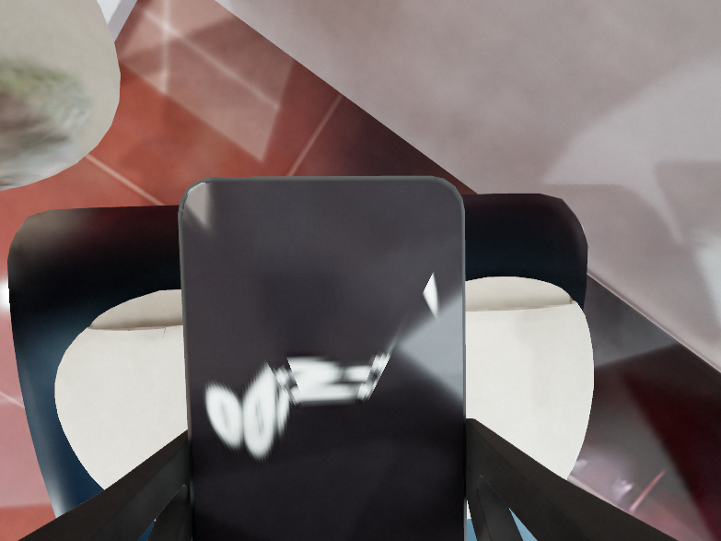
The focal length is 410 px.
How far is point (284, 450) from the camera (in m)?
0.103
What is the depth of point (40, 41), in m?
0.153
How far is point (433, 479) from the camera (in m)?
0.106
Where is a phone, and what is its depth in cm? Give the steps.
Location: (333, 420)
Endpoints: (187, 411), (465, 409)
Size in the image = sqrt((465 - 187)^2 + (411 - 409)^2) = 278 px
Actual size ≈ 7.1 cm
Distance from the camera = focal length * actual size / size in the image = 410 * 7.1 / 278 = 10.5 cm
